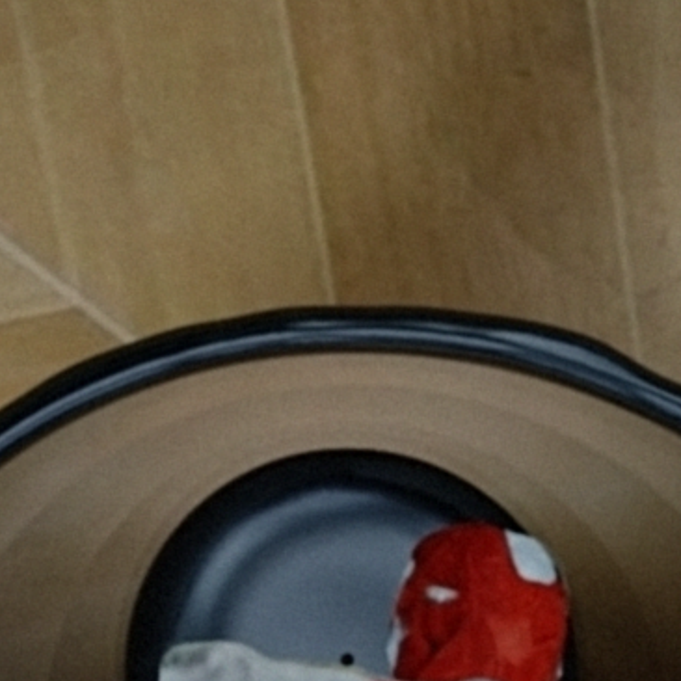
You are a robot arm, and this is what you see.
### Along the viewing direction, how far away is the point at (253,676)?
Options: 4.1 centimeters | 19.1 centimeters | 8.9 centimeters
19.1 centimeters

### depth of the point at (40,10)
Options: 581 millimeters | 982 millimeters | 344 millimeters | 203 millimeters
581 millimeters

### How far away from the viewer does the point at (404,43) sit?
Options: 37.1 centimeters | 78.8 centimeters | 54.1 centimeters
54.1 centimeters

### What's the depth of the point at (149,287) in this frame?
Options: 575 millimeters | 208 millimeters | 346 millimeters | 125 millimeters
575 millimeters

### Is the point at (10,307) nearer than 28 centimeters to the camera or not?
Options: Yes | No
No

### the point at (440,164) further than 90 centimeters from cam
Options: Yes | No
No

